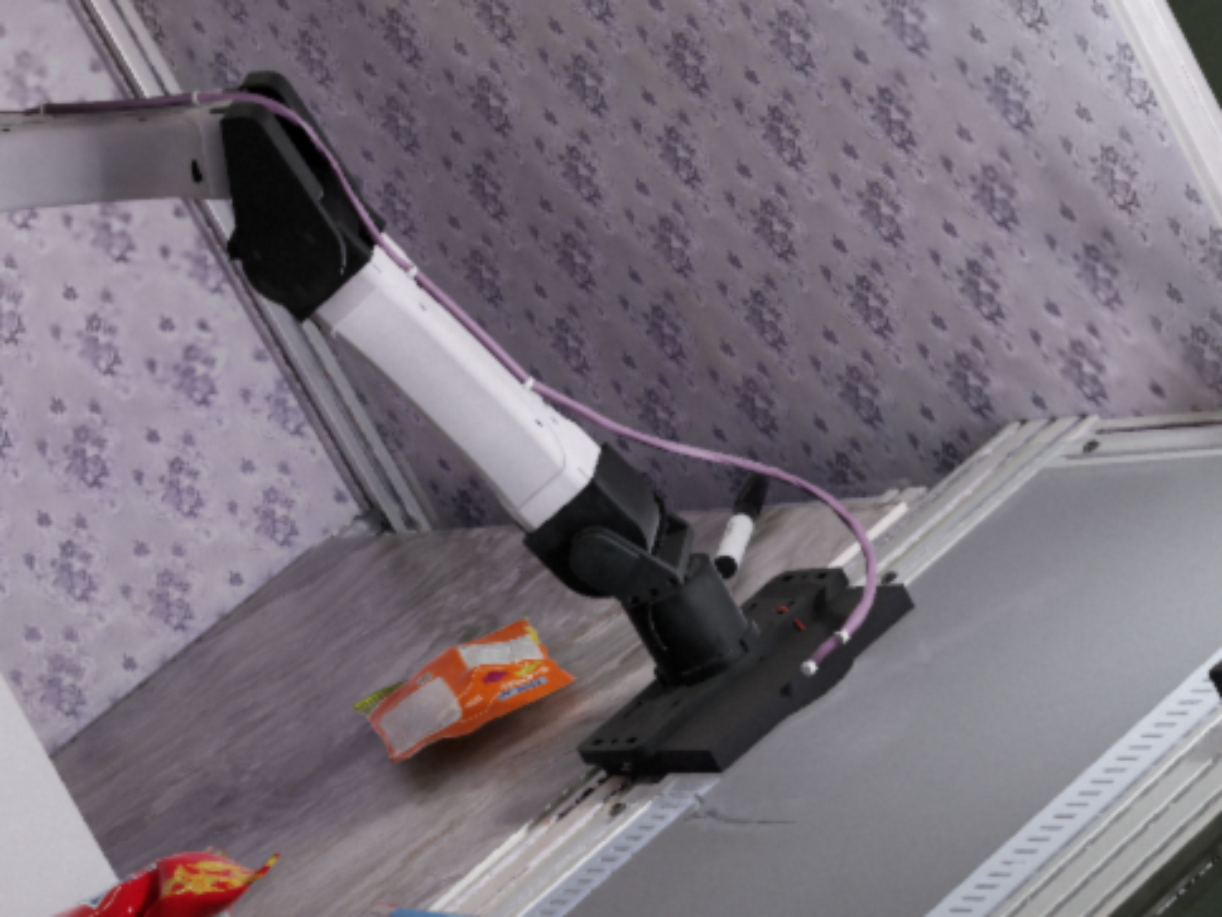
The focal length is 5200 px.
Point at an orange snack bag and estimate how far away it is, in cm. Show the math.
Location: (470, 670)
Edges: (376, 730), (544, 648)
Apparent span = sqrt((544 - 376)^2 + (730 - 648)^2) = 187 px
Real span: about 12.5 cm
Distance from the camera = focal length * real span / apparent span = 5200 * 12.5 / 187 = 347.6 cm
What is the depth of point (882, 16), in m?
3.28
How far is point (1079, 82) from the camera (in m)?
3.18
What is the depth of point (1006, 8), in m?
3.19
